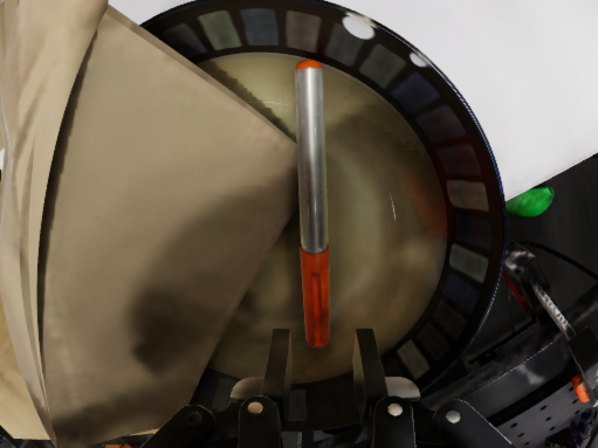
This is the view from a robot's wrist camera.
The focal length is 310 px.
Distance from the claw tips to the surface at (349, 445) is estimated at 131 millimetres.
The straight-line distance between the gripper tips and the surface at (571, 4) is 295 millimetres.
Measured along the approach axis, the fingertips are short of the surface at (318, 390) by 10 millimetres.
In the wrist camera view, aligning the jaws with the surface at (318, 390) takes a move of 2 millimetres to the left and 46 millimetres down.
